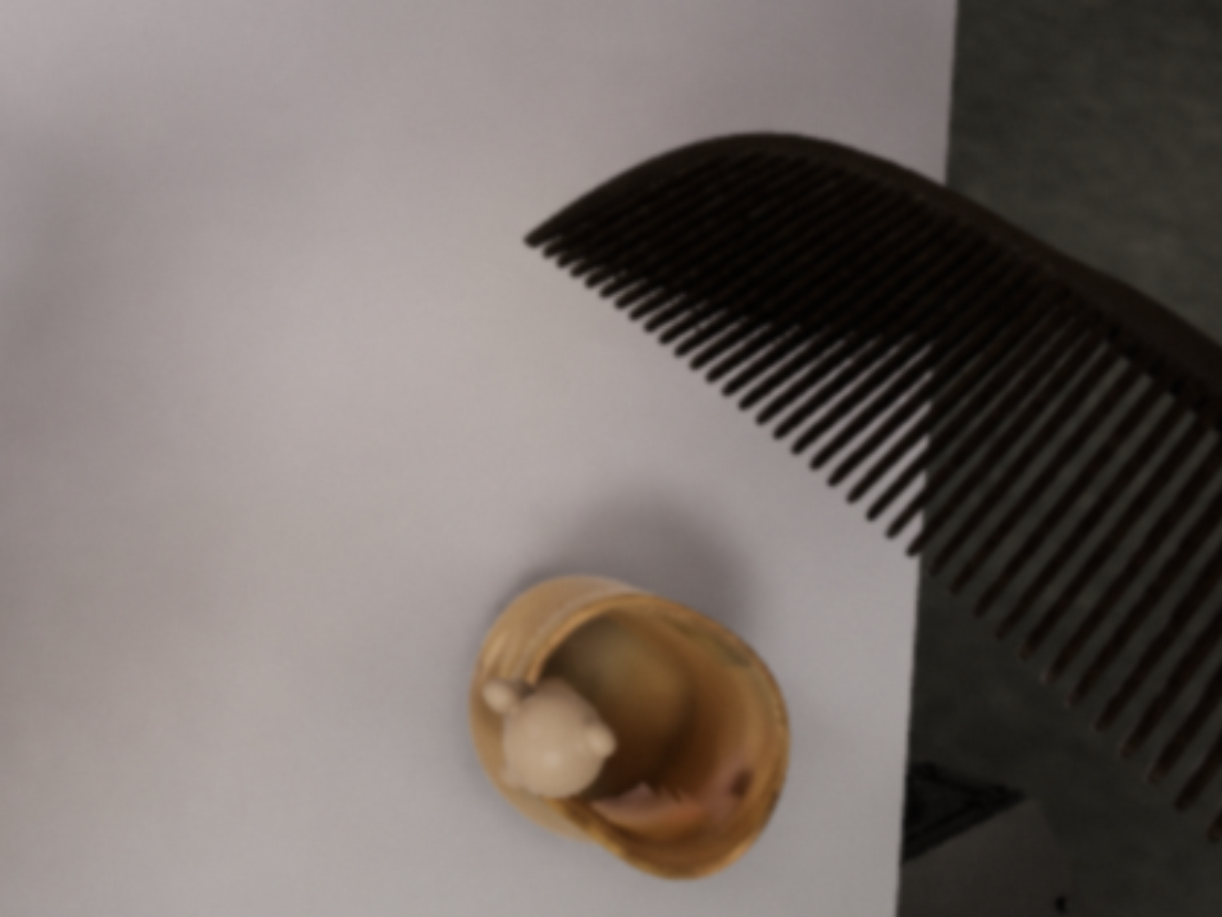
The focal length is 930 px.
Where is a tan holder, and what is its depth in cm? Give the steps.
Pixel: (682, 796)
Edges: (477, 658), (782, 789)
Apparent span = sqrt((782 - 477)^2 + (789 - 658)^2) = 332 px
True span: about 9.7 cm
Distance = focal length * true span / apparent span = 930 * 9.7 / 332 = 27.2 cm
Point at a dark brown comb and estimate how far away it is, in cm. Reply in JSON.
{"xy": [766, 225], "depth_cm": 11.9}
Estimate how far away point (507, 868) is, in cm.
31.0
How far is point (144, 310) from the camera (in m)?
0.33
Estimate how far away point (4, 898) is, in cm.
29.5
